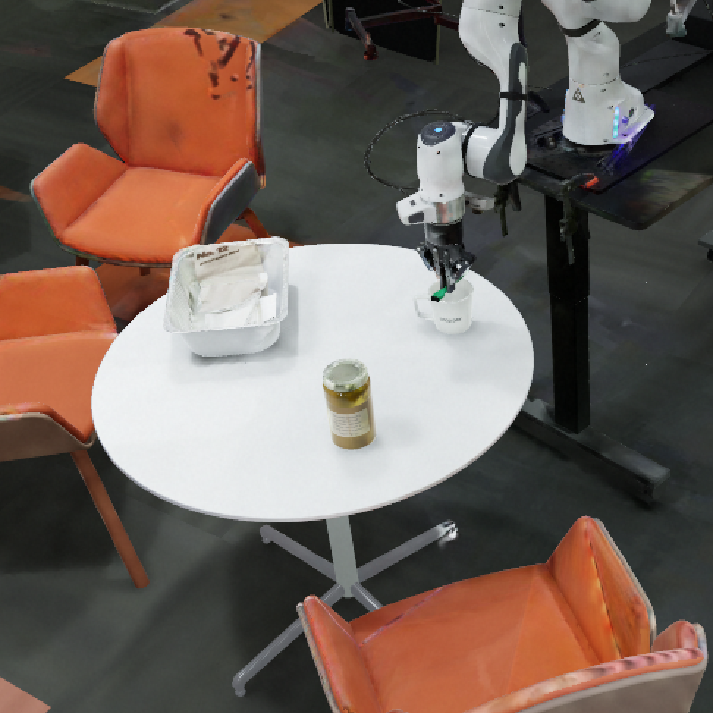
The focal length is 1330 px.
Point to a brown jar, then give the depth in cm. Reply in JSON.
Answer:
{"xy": [341, 405], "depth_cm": 243.2}

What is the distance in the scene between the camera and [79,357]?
3.31 metres

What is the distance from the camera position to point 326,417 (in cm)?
259.0

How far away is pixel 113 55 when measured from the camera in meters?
3.98

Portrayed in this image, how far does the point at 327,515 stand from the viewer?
2.37 meters

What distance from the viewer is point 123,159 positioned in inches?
162.43

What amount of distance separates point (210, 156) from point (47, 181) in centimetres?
50.0

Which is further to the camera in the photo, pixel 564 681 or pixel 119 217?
pixel 119 217

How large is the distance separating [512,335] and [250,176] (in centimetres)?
134.0

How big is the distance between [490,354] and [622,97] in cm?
70.8

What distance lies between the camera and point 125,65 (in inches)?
158.10

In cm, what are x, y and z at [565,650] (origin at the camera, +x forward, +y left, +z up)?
(242.8, -38.3, -53.8)

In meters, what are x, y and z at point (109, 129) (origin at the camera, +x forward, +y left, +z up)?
(4.037, 0.751, 0.689)

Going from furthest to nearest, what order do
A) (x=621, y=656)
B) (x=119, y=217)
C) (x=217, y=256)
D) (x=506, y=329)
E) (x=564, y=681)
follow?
(x=119, y=217)
(x=217, y=256)
(x=506, y=329)
(x=621, y=656)
(x=564, y=681)

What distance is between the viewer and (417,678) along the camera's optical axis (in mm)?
2408

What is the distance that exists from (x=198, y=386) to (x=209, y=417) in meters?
0.11

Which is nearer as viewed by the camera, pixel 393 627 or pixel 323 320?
pixel 393 627

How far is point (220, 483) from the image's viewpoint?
2.47 m
